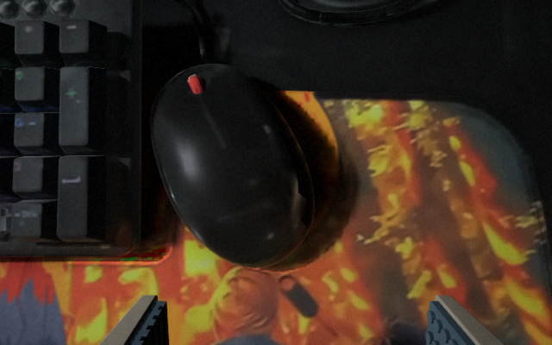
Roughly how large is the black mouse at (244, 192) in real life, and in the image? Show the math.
Physical size ≈ 10.0 cm
Opposite edges: (183, 70), (279, 262)
Size in the image = √((279 − 183)² + (262 − 70)²) = 215 px
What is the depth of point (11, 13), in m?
0.163
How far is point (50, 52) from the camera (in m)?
0.152
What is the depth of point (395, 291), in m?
0.162
